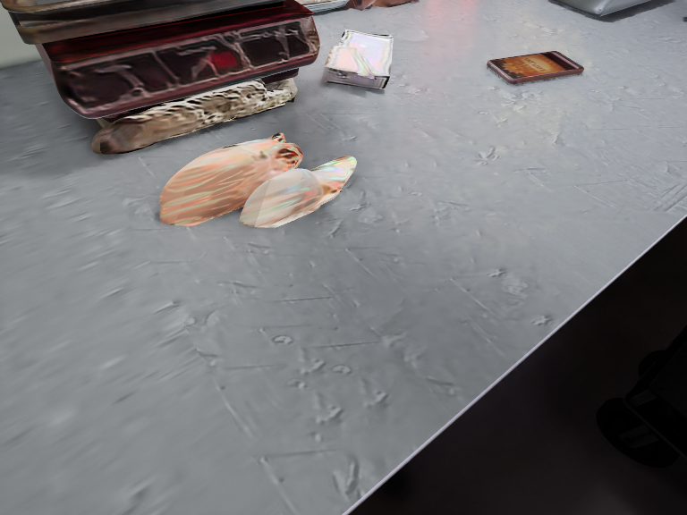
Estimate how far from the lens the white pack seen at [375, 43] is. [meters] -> roughly 0.664 meters
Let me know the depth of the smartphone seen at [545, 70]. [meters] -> roughly 0.682 meters
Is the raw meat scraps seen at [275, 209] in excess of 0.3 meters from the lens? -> yes
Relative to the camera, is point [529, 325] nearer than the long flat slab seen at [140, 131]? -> yes
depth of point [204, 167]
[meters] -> roughly 0.396 meters
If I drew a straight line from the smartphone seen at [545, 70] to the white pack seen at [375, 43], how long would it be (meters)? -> roughly 0.314 meters
